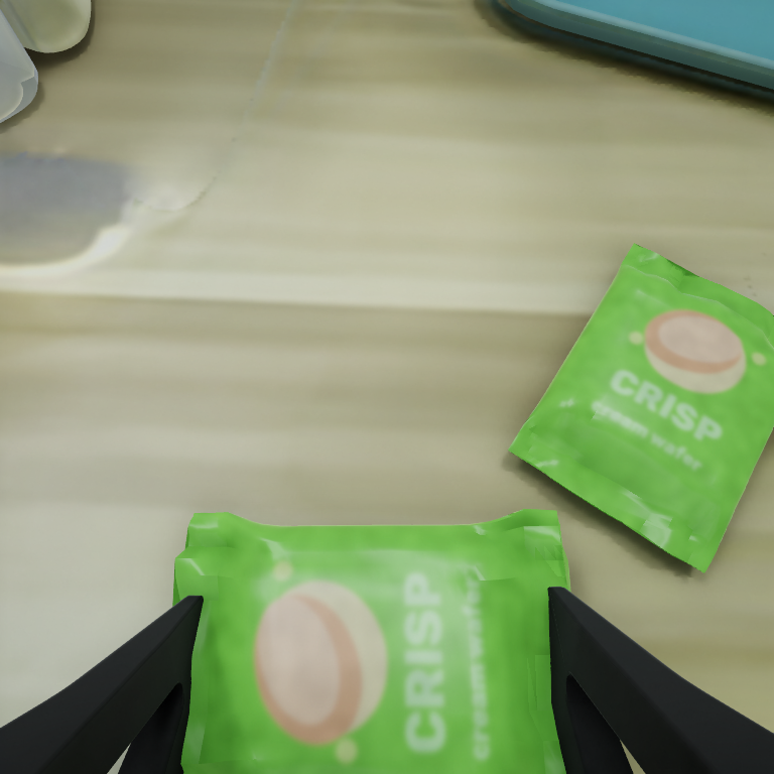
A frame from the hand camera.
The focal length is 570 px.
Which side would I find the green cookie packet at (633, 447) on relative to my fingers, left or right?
Right.

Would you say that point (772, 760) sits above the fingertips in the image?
No.

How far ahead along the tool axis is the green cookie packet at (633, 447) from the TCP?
3.2 cm.

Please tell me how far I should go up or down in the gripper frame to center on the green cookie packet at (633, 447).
1.9 cm up.

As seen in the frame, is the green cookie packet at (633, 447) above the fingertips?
Yes.

